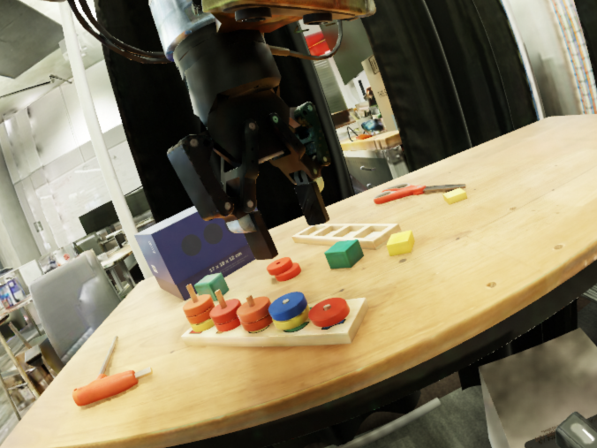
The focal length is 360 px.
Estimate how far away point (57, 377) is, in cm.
39.3
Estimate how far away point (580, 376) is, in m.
0.612
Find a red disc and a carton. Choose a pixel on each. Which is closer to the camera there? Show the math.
Red disc: pixel (339, 304), depth ~ 30.9 cm
Carton: pixel (578, 375), depth ~ 62.1 cm
Compare the depths: 30.9 < 62.1
Closer: red disc
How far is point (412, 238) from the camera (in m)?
0.429
